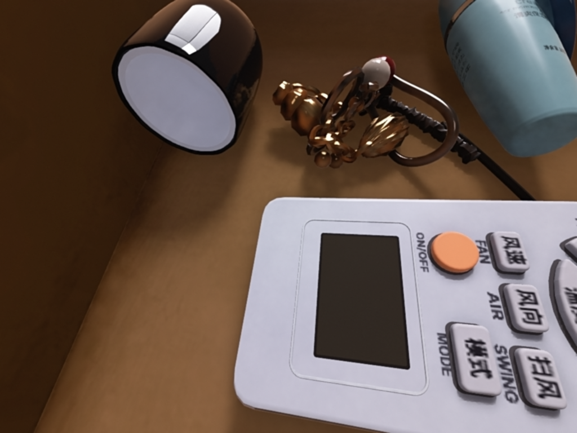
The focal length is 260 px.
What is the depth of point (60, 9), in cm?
6.2
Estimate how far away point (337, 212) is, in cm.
6.3
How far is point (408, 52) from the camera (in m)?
0.112
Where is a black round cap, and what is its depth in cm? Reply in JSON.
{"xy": [204, 51], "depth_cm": 6.3}
